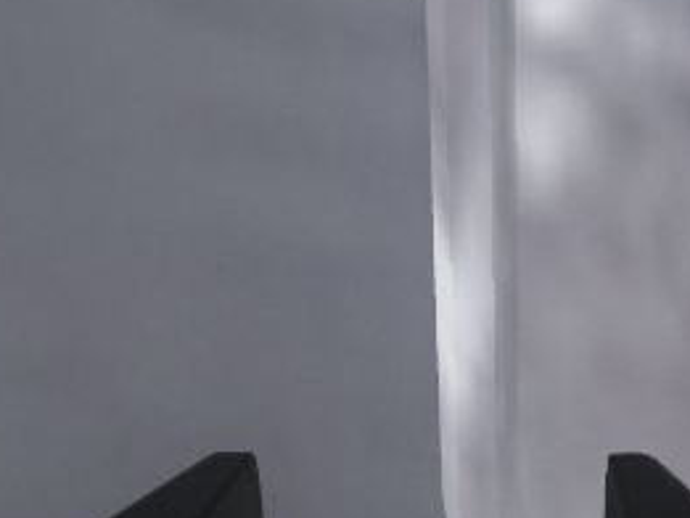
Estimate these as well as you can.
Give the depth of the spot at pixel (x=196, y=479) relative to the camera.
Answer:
8.9 cm
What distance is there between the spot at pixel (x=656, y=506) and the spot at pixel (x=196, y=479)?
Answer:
2.7 cm
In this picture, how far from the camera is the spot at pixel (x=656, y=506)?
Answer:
8.1 cm
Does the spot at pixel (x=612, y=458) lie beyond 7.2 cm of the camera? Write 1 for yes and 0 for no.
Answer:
1
